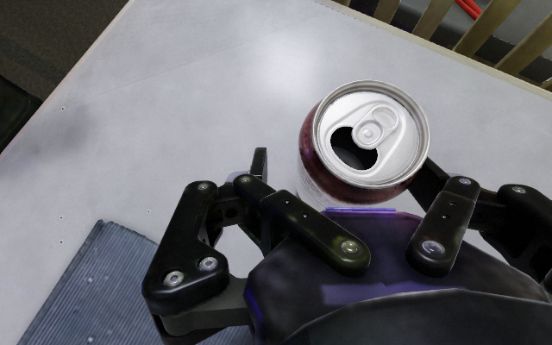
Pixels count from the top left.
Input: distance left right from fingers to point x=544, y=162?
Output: 20.7cm to the right.
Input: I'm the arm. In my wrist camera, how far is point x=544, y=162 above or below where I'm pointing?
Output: 3.4cm down.
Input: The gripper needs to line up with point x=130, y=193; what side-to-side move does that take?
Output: 18.1cm to the left.
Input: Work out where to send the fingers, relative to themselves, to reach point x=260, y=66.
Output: 5.9cm to the left, 3.6cm up, 13.4cm forward.
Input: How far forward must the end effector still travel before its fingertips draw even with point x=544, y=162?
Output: 5.8cm.
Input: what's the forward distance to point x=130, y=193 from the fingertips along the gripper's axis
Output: 4.0cm.
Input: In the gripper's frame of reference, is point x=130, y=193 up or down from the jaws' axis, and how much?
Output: 6.8cm down.
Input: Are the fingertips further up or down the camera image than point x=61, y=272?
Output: Up.
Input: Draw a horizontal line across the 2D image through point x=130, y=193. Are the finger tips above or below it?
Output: Above.
